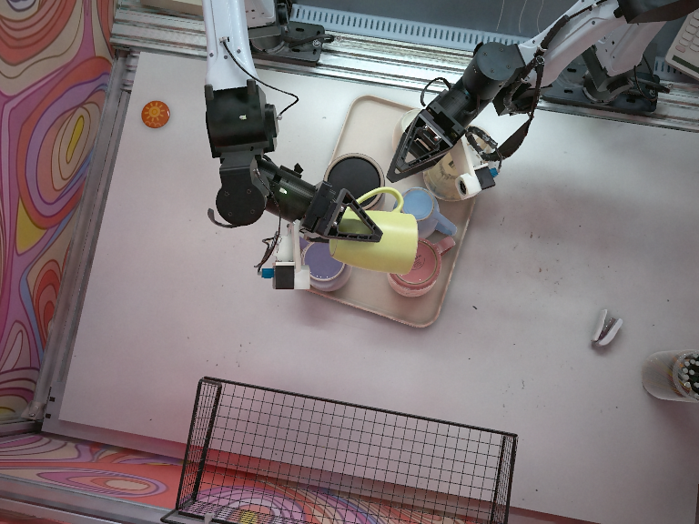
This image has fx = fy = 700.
Query: How far is the light green mug @ (x=403, y=241) to the wire basket @ (x=213, y=414)?
Result: approximately 0.3 m
Query: Distance of the wire basket @ (x=213, y=414) from the lens?
Result: approximately 0.9 m
Query: What's the distance from my viewpoint to point (x=418, y=398)?
Result: approximately 1.2 m
Query: How far off is the small round orange badge @ (x=157, y=113) from whoever took this picture?
Result: approximately 1.3 m
Query: Work out how far the clear pencil cup @ (x=660, y=376) is from the camera's viewpoint.
Result: approximately 1.1 m
Query: Give me the depth of the light green mug @ (x=403, y=241).
Result: approximately 0.9 m
Query: what is distance of point (x=641, y=252) to the camera
Result: approximately 1.2 m
